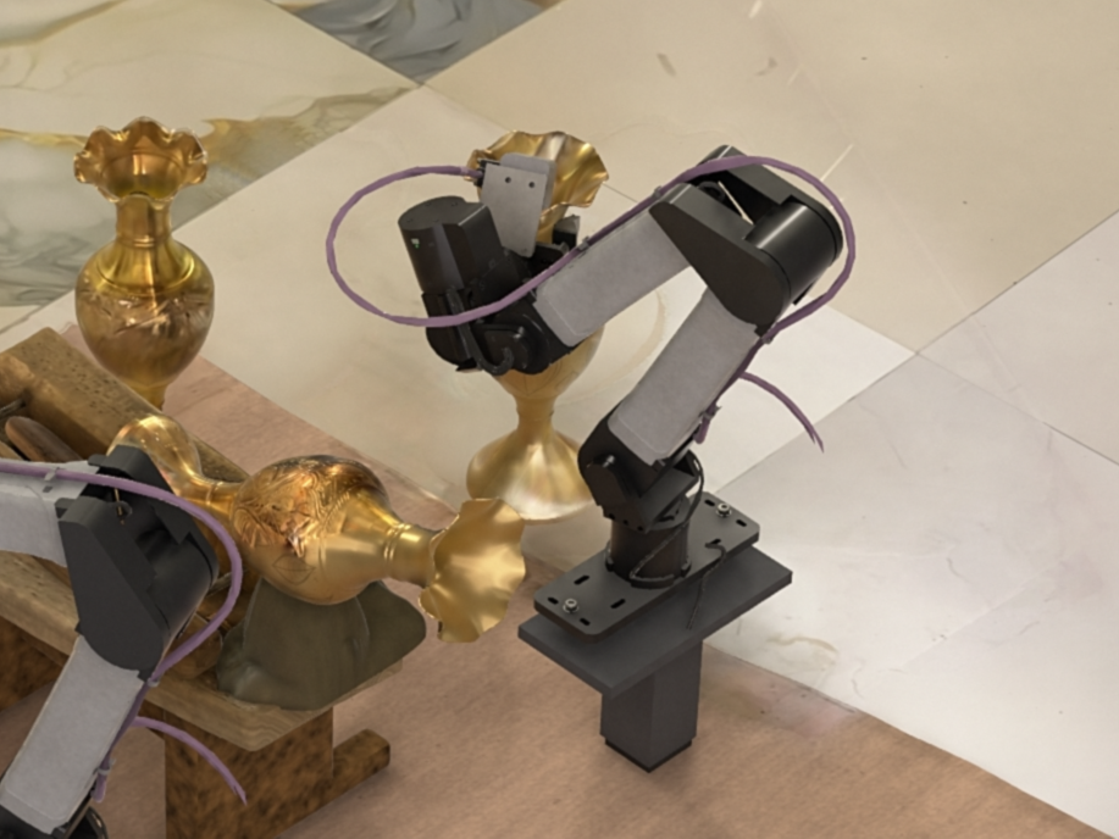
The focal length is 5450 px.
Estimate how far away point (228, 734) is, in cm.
414.2
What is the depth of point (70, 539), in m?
3.67
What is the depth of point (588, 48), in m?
5.26
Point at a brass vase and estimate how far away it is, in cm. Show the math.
Position in the image: (344, 526)
Edge pixels: (294, 597), (330, 454)
Span in pixels = √((330 - 294)² + (597 - 454)²) = 147 px
True span ≈ 11.0 cm
Depth = focal length × true span / span in pixels = 5450 × 11.0 / 147 = 407.8 cm
